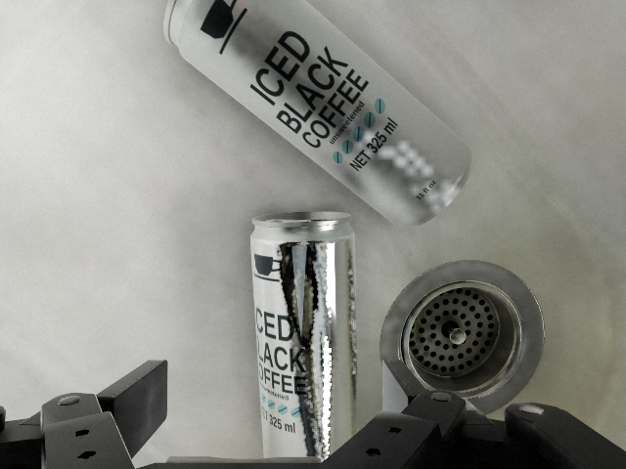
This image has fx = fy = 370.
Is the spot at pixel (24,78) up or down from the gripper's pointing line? up
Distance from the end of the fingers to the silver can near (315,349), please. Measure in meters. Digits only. 0.044
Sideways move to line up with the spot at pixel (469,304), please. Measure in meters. right: 0.131
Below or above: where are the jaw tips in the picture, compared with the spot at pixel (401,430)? Above
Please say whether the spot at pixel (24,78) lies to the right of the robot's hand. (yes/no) No
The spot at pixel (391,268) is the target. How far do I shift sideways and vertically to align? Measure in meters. right: 0.065, then up: 0.038
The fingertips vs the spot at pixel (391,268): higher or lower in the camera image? Lower
